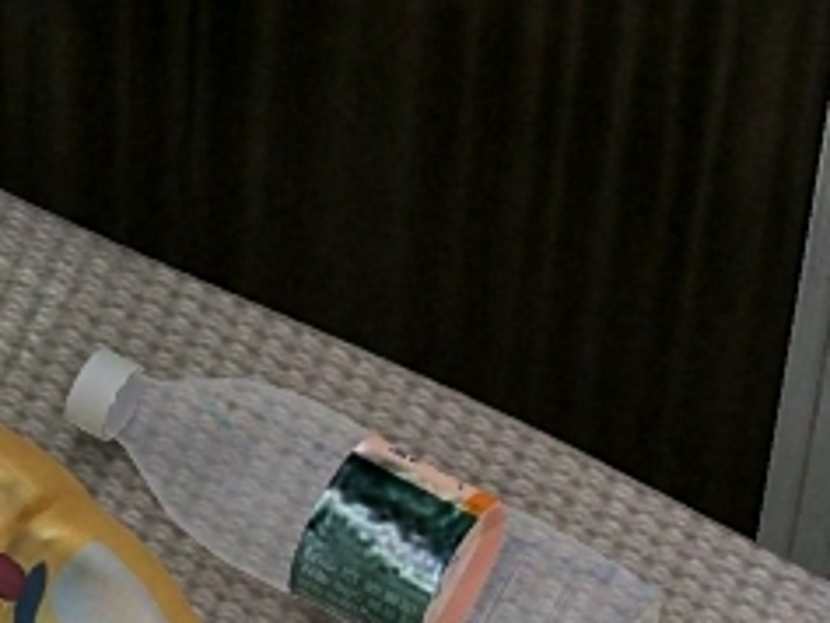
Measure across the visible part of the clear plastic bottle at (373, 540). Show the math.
True size ≈ 6.2 cm
Endpoints: (334, 615), (416, 459)
Size in the image = √((416 - 334)² + (615 - 459)²) = 176 px
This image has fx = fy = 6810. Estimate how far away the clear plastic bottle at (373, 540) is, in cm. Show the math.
Depth = focal length · true size / size in the image = 6810 · 6.2 / 176 = 239.9 cm
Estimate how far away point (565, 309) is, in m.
2.648
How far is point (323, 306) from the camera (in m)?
2.703
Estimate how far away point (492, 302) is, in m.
2.660
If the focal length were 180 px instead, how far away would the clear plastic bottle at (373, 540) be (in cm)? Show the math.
Depth = focal length · true size / size in the image = 180 · 6.2 / 176 = 6.3 cm
